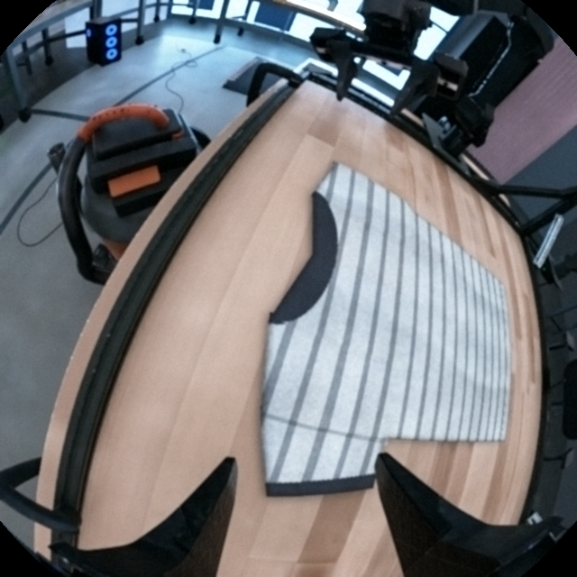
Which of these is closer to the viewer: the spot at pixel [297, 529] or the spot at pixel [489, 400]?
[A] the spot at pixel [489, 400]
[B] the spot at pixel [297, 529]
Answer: B
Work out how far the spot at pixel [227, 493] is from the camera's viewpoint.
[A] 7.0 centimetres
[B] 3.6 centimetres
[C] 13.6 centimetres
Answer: A
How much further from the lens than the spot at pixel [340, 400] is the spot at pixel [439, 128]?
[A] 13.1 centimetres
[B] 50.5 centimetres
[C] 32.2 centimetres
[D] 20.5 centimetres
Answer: C
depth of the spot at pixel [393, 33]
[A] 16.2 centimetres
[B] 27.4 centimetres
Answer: A
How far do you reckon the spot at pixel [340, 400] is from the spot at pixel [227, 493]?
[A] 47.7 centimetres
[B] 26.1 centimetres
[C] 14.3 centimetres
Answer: C
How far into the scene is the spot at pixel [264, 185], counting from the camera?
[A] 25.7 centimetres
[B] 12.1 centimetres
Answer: A
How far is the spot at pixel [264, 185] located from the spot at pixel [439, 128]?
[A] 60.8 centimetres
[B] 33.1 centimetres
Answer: A
